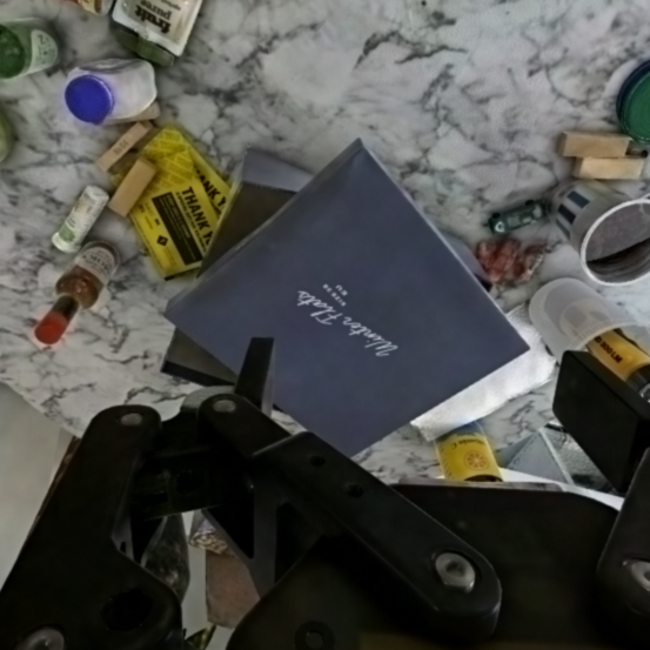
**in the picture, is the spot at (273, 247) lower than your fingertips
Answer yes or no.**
No.

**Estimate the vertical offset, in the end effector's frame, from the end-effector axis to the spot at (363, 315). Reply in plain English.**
Move 0.131 m down.

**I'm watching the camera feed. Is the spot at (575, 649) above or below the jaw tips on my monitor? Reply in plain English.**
In the image, the spot at (575, 649) is below the jaw tips.

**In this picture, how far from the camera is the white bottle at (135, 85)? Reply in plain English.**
Looks like 0.488 m.

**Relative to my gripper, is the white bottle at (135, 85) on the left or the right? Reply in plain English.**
Left, no doubt.

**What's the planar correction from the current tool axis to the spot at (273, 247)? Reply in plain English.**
It's 0.070 m left and 0.048 m down.

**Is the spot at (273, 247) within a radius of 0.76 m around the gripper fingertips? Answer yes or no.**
Yes.

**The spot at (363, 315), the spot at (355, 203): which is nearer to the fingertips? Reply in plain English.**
The spot at (355, 203) is closer.

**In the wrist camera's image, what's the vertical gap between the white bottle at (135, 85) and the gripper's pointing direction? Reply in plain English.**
About 0.105 m up.

